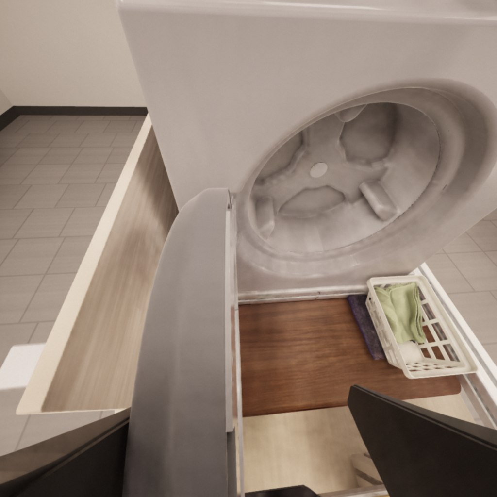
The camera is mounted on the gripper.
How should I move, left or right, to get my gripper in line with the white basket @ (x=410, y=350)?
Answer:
right
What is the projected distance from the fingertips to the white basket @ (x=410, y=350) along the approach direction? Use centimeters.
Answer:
20.7 centimeters
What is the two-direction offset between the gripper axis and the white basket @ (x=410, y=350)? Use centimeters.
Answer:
right 26.1 centimeters and down 18.4 centimeters
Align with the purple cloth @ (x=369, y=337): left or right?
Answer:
right
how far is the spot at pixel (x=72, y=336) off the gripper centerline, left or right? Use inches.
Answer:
left 3.7 inches
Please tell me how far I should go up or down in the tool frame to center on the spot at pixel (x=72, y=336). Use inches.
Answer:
up 0.7 inches
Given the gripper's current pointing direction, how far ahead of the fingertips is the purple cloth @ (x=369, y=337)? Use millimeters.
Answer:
221 millimeters
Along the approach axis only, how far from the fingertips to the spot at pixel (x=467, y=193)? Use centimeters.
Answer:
16.5 centimeters
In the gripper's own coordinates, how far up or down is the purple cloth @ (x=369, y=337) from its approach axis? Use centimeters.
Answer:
down 17.0 centimeters
